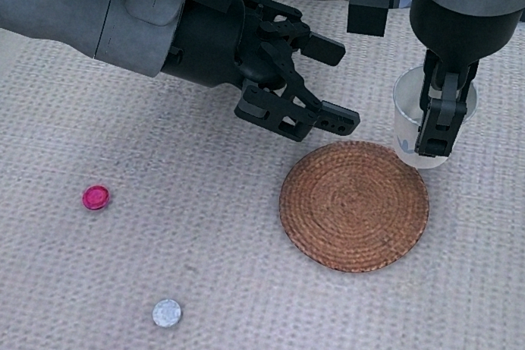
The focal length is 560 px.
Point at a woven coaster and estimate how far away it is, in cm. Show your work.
Location: (353, 217)
Edge pixels: (299, 160), (408, 251)
Span in the image = sqrt((408 - 299)^2 + (251 - 160)^2) = 142 px
Physical span: about 15.6 cm
Depth = focal length * physical span / span in the image = 560 * 15.6 / 142 = 61.5 cm
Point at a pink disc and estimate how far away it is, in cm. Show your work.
Location: (92, 199)
Edge pixels: (86, 207), (105, 188)
Span in the image = sqrt((105 - 86)^2 + (207 - 188)^2) = 27 px
Physical span: about 2.9 cm
Depth = focal length * physical span / span in the image = 560 * 2.9 / 27 = 60.1 cm
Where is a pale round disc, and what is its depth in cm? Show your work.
Location: (171, 315)
Edge pixels: (156, 324), (177, 303)
Span in the image = sqrt((177 - 156)^2 + (324 - 303)^2) = 30 px
Physical span: about 2.8 cm
Depth = focal length * physical span / span in the image = 560 * 2.8 / 30 = 52.3 cm
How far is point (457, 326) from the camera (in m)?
0.540
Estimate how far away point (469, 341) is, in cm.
53.3
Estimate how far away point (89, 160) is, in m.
0.645
